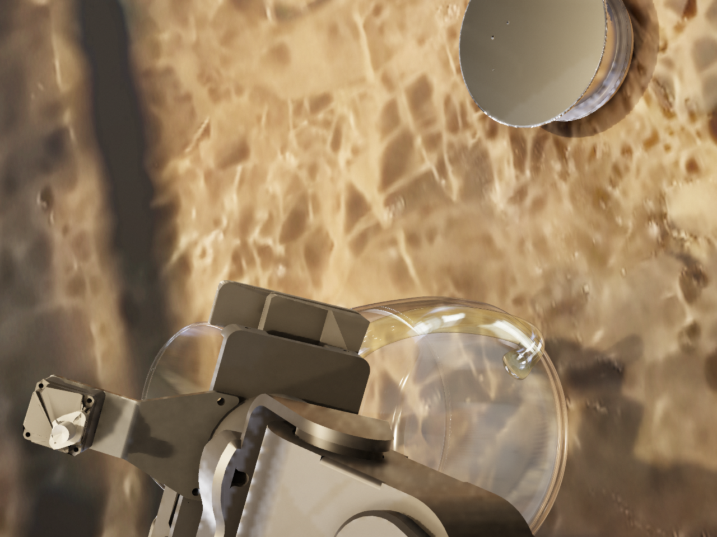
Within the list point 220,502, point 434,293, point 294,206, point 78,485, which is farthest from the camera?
point 78,485

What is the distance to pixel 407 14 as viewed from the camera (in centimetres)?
113.4

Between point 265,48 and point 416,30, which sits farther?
point 265,48

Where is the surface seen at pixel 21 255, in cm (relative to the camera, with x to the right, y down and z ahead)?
(-21.5, -0.8, 133.1)

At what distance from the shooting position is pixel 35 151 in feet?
4.364

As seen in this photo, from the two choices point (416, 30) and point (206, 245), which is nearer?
point (416, 30)

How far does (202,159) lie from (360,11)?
142mm

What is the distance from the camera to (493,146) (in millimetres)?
1088

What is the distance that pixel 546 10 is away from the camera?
1.021 meters

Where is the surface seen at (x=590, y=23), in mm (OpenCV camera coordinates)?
(112, -118, 1004)

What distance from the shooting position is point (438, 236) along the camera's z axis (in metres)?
1.107

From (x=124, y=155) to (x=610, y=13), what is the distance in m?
0.369

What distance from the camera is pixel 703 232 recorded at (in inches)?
39.37

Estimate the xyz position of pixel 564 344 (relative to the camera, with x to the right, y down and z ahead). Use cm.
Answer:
(10.4, 3.8, 104.8)

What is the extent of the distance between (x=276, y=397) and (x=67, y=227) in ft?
1.682

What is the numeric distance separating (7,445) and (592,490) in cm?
45.0

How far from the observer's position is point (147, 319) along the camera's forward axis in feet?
4.100

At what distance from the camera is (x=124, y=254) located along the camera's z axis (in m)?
1.267

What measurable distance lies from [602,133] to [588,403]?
13.5cm

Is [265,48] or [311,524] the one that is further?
[265,48]

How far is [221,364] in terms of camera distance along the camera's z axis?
871 millimetres

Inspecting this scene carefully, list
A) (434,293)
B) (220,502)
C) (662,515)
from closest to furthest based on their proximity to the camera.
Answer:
(220,502) → (662,515) → (434,293)

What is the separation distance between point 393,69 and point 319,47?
5.8 centimetres
